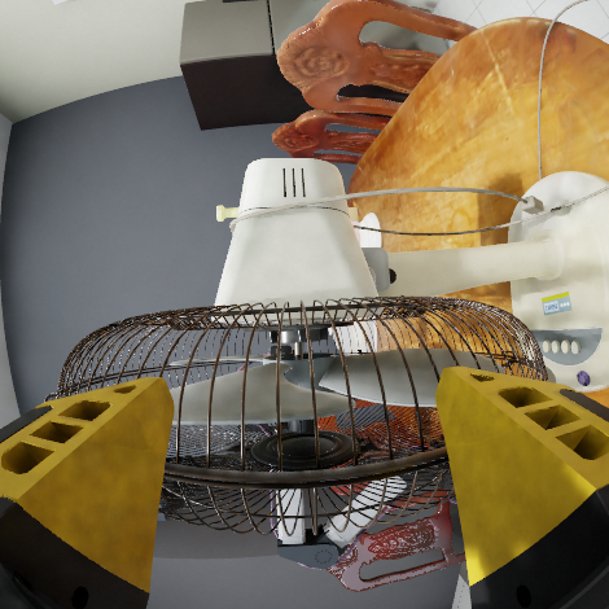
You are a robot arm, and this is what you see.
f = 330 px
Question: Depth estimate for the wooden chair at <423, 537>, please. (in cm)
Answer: 108.2 centimeters

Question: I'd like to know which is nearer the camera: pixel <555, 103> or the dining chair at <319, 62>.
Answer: pixel <555, 103>

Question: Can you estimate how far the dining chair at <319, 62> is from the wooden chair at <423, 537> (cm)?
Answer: 162.1 centimeters

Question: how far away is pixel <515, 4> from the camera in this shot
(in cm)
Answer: 80.2 centimeters

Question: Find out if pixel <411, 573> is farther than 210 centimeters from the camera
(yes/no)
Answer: no

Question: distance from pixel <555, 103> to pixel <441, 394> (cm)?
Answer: 46.0 centimeters

